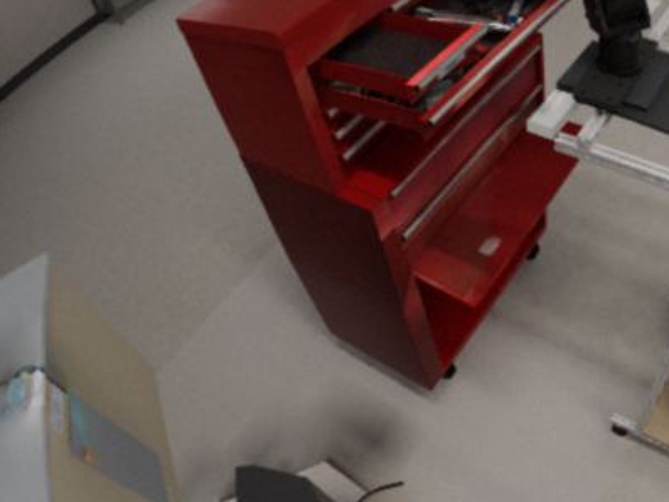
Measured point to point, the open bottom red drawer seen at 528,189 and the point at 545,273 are 0.57 m apart.
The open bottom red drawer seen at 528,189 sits 1.10 m from the camera.
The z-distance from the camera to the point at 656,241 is 1.53 m.
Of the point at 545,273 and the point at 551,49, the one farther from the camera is the point at 551,49.
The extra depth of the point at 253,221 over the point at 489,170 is 0.94 m.
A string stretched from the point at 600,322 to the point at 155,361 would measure 1.40 m.
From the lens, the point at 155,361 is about 1.81 m away.
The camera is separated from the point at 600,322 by 1.43 m.
